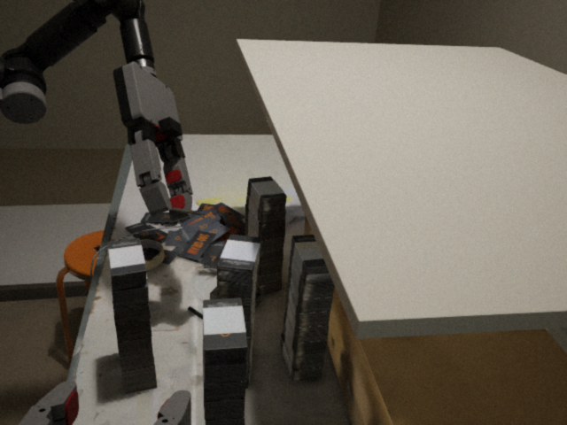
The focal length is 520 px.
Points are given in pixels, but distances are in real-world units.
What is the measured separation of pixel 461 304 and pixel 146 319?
55.5cm

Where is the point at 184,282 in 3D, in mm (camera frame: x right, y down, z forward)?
(-208, 146, 1102)

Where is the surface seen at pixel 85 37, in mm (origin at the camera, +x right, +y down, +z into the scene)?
(-369, -326, 976)

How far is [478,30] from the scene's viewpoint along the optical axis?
218.7 cm

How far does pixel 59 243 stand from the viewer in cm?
244.1

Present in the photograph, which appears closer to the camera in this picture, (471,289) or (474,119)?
(471,289)

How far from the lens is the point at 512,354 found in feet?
2.489

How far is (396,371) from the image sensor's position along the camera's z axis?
71.5 cm

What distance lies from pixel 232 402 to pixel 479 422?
0.307m

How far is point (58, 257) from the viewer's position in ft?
7.682

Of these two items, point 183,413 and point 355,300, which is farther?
point 183,413

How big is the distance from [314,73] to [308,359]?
0.474m

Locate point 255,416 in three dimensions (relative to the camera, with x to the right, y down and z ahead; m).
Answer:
(-0.043, 0.317, 0.813)

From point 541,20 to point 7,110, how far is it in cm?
168.1

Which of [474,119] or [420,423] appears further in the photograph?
[474,119]

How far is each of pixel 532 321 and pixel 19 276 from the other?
88.82 inches

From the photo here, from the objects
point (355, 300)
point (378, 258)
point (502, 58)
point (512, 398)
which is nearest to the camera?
point (355, 300)

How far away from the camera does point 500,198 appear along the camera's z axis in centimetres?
49.5

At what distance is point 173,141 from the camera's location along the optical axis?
0.971m

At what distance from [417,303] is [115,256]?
545 mm

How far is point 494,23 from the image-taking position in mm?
2068

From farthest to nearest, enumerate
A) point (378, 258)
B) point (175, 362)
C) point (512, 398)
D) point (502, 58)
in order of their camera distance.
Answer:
point (502, 58) → point (175, 362) → point (512, 398) → point (378, 258)

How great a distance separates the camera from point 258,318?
1.015 metres
